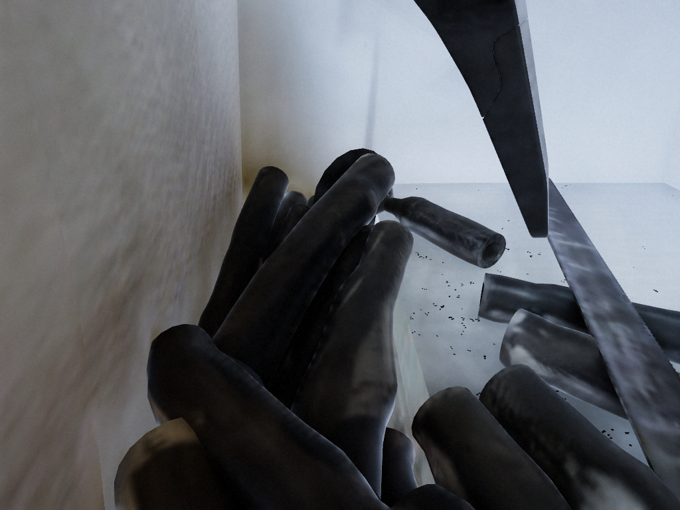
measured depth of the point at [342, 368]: 9.3 cm
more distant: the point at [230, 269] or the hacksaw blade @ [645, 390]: The point at [230, 269]
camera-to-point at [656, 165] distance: 21.7 cm
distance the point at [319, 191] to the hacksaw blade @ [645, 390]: 11.5 cm
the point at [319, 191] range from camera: 17.1 cm
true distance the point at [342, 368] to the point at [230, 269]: 6.2 cm
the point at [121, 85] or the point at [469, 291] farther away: The point at [469, 291]
